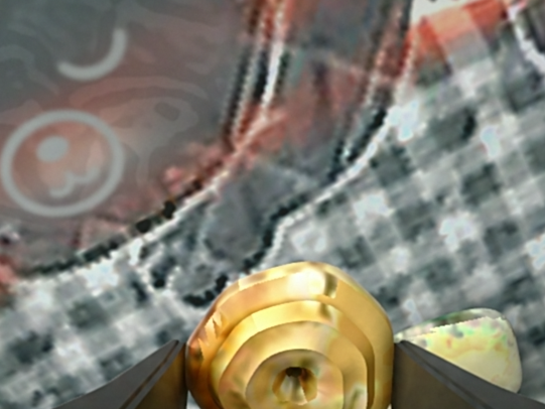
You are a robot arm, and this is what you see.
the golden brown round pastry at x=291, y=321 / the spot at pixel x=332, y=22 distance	9.7 cm
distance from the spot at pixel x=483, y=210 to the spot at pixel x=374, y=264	3.6 cm
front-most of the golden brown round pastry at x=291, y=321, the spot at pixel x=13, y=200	The golden brown round pastry at x=291, y=321
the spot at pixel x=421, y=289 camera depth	22.4 cm
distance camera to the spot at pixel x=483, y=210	21.4 cm
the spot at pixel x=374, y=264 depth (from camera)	21.9 cm
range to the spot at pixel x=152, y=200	20.7 cm
